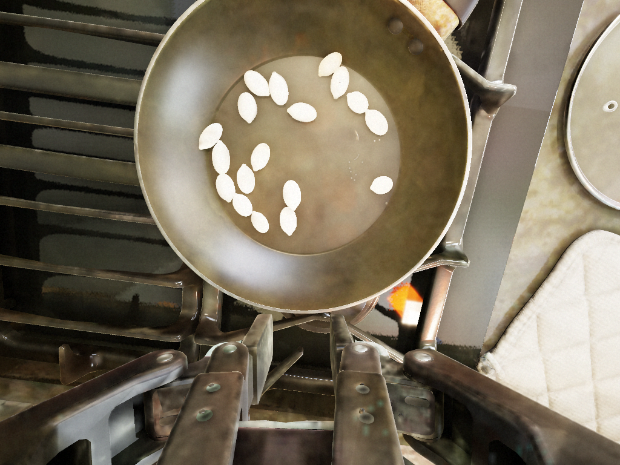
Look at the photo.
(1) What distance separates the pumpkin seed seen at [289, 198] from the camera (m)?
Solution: 0.213 m
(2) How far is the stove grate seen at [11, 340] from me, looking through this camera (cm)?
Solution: 28.2 cm
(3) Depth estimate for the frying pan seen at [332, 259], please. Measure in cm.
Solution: 22.2 cm
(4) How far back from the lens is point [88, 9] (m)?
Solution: 0.243 m
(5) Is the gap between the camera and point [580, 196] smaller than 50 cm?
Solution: yes
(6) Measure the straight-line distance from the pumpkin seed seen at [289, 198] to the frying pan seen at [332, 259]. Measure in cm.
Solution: 5.7 cm
